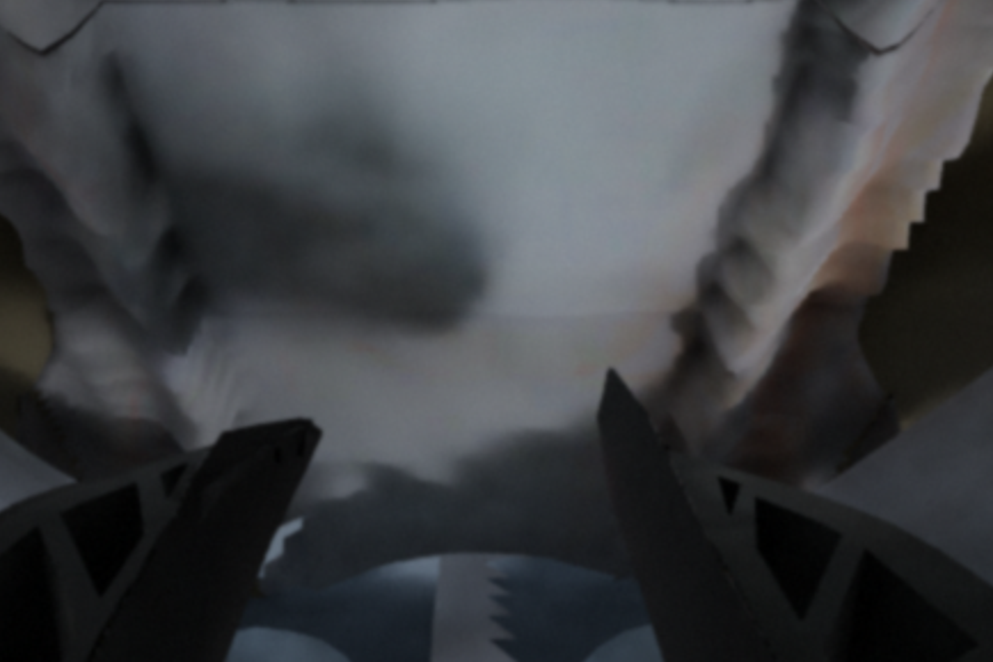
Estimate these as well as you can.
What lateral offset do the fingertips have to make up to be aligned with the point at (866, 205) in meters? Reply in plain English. 0.06 metres right, approximately.
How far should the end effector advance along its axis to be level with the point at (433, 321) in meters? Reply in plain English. Approximately 0.03 metres.
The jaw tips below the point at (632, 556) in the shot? No.
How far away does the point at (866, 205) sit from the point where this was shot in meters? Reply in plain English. 0.13 metres.
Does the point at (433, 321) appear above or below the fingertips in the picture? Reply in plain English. The point at (433, 321) appears above the fingertips in the picture.
